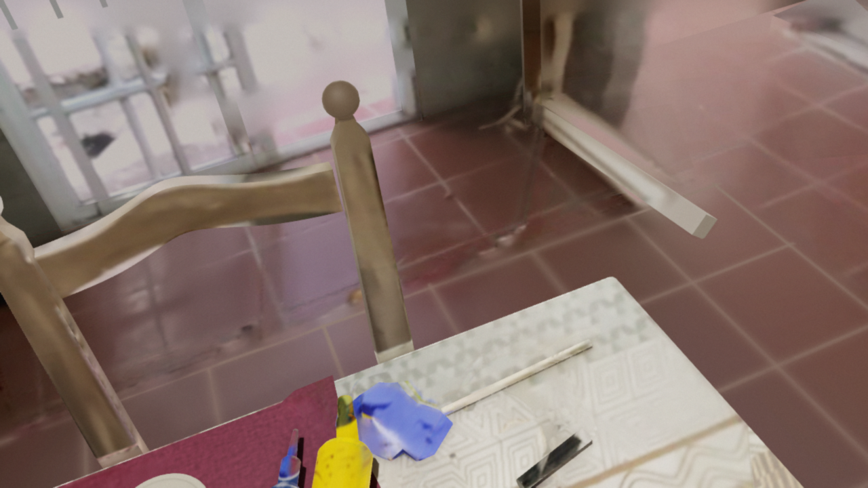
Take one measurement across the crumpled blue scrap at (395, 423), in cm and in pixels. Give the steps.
Actual span ~ 8.2 cm
Edges: (375, 455), (412, 399)
Apparent span = sqrt((412 - 375)**2 + (455 - 399)**2) = 67 px
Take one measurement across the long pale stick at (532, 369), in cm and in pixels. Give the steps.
Actual span ~ 21.2 cm
Edges: (442, 412), (591, 342)
Apparent span = sqrt((591 - 442)**2 + (412 - 342)**2) = 165 px
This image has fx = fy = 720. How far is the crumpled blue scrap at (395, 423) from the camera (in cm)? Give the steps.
Distance from the camera = focal length * actual span / apparent span = 720 * 8.2 / 67 = 88.1 cm
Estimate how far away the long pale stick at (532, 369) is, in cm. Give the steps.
Distance from the camera = focal length * actual span / apparent span = 720 * 21.2 / 165 = 92.5 cm
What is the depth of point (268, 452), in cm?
85.7
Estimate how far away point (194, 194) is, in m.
0.81
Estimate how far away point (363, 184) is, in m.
0.87
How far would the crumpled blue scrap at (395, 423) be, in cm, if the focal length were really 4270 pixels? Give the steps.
Distance from the camera = focal length * actual span / apparent span = 4270 * 8.2 / 67 = 522.6 cm
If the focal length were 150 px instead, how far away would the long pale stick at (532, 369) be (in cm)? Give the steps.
Distance from the camera = focal length * actual span / apparent span = 150 * 21.2 / 165 = 19.3 cm
